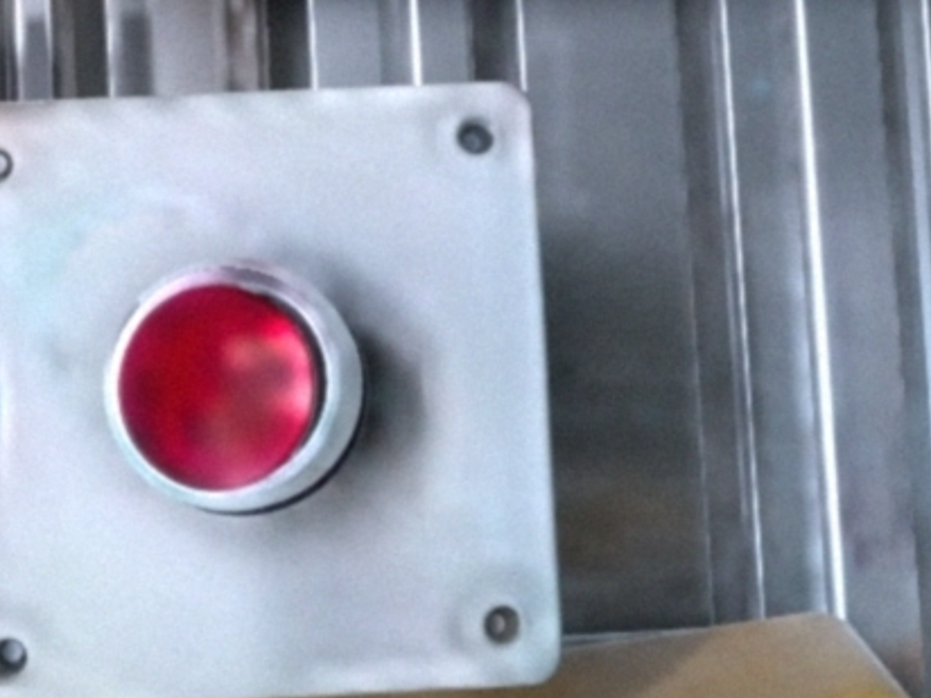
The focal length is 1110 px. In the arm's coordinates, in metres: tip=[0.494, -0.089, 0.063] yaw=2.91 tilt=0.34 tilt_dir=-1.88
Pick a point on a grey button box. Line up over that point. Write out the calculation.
Grey button box: at (346, 294)
Going straight down, the gripper lands at: (454, 446)
Error right in the picture ≈ -0.013 m
Error up in the picture ≈ 0.019 m
Picture right, in the arm's axes = (cos(yaw), sin(yaw)) = (cos(2.91), sin(2.91)) = (-0.973, 0.230)
Picture up, in the arm's axes = (-sin(yaw), cos(yaw)) = (-0.230, -0.973)
Move = error right * picture right + error up * picture up = -0.013 * (-0.973, 0.230) + 0.019 * (-0.230, -0.973) = (0.008, -0.021) m
New position = tip + move = (0.494, -0.089) + (0.008, -0.021) = (0.502, -0.110) m
Length of the move = sqrt(0.008^2 + (-0.021)^2) = 0.022 m
Lined up to begin with (within 0.02 m)? 0.022 >= 0.02, so no
